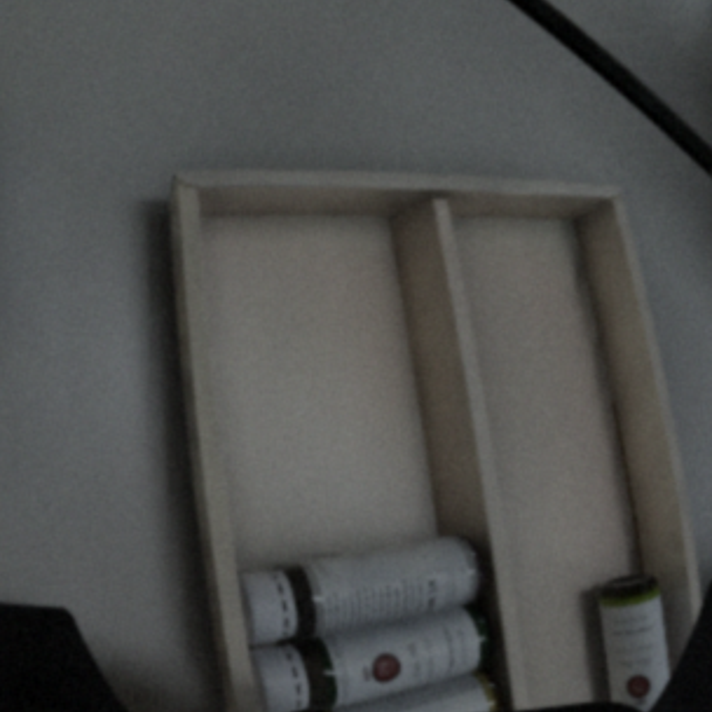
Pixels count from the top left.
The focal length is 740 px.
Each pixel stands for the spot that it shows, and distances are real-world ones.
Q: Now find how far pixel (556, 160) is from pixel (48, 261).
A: about 21.6 cm
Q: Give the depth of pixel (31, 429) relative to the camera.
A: about 21.3 cm
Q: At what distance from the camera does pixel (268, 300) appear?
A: about 24.8 cm
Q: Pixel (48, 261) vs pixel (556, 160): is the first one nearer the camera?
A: yes
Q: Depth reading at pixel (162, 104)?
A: about 24.9 cm
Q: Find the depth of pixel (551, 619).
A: about 26.4 cm
